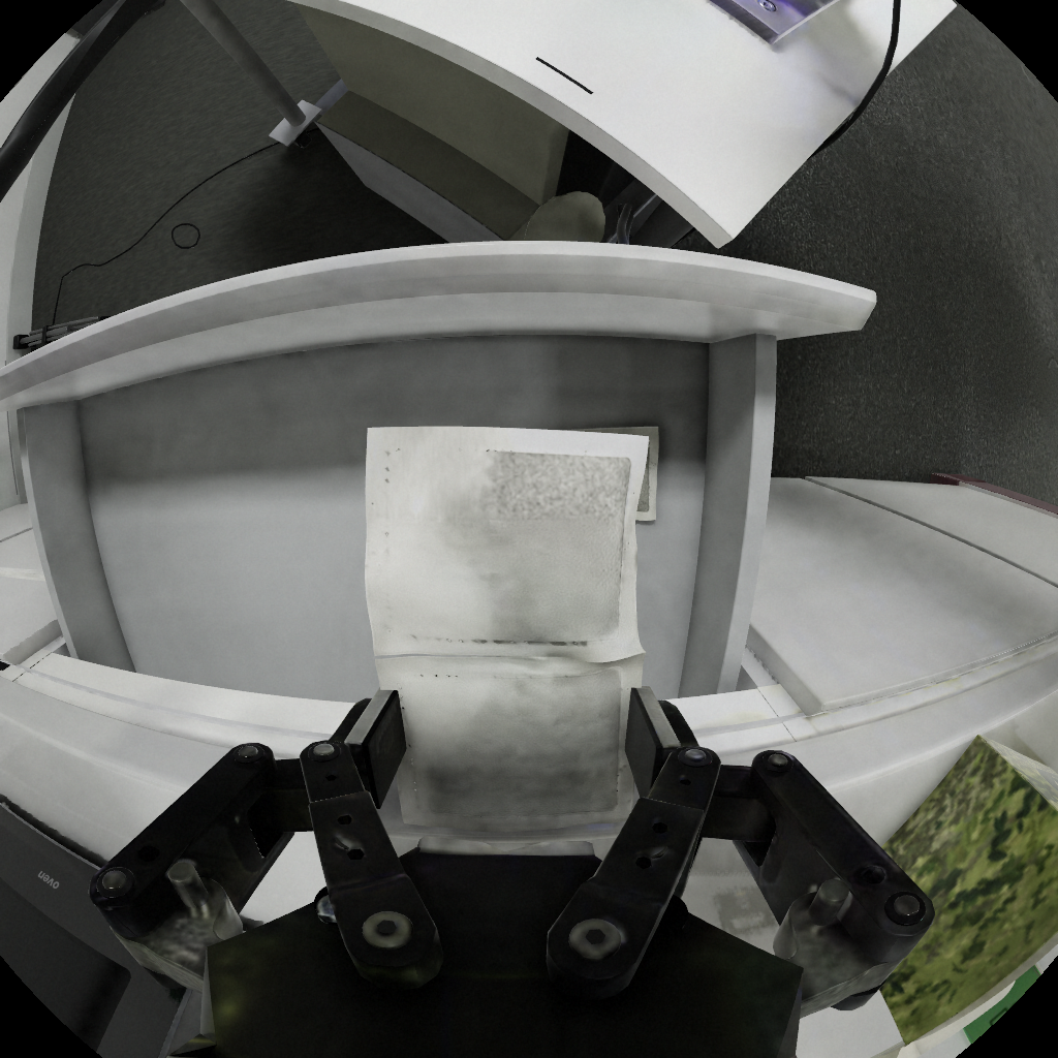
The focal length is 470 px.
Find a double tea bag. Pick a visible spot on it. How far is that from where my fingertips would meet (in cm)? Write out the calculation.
Where the fingertips would meet: pixel (515, 704), depth ~ 14.4 cm
Double tea bag: pixel (489, 520), depth ~ 11.7 cm
Forward = object depth - fingertip depth = 11.7 - 14.4 = -2.7 cm
Right of the fingertips ~ -0.5 cm
Down from the fingertips ~ -5.9 cm
Distance = sqrt(forward**2 + right**2 + down**2) = sqrt((-2.7)**2 + (-0.5)**2 + (-5.9)**2) = 6.5 cm
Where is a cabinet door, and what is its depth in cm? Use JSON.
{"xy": [881, 612], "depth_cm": 29.9}
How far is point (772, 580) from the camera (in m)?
0.377
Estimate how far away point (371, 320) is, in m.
0.206
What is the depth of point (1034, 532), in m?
0.472
